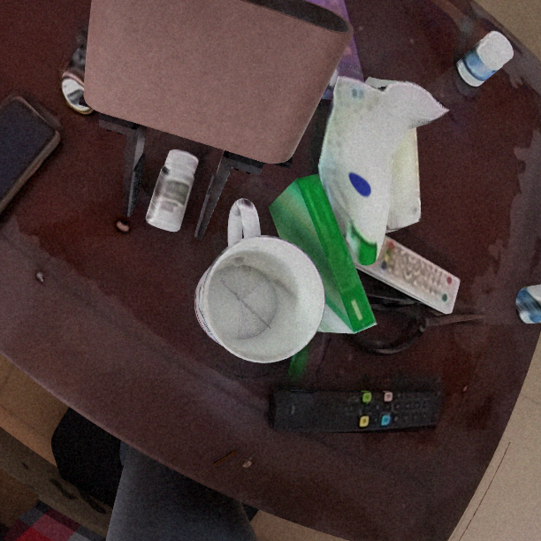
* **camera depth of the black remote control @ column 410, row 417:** 15 in
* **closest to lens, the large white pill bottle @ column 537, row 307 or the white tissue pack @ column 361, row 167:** The white tissue pack
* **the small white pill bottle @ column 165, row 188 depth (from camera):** 13 in
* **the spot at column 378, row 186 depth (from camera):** 13 in
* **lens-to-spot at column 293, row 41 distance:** 7 in
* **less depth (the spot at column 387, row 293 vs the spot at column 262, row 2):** The spot at column 262, row 2
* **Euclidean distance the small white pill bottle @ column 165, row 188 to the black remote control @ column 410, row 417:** 12 in
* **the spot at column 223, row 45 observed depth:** 7 in
